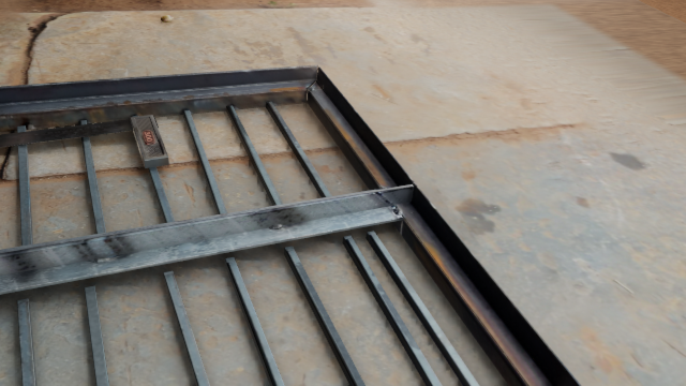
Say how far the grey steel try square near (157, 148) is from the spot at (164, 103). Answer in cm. 13.0
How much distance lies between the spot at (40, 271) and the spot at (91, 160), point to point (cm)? 23.7
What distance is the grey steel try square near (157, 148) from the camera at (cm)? 85.5
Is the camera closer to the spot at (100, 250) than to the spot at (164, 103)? Yes
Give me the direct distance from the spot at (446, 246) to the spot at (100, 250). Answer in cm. 41.3
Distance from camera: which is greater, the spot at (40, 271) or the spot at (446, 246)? spot at (446, 246)
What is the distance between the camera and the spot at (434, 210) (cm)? 77.5
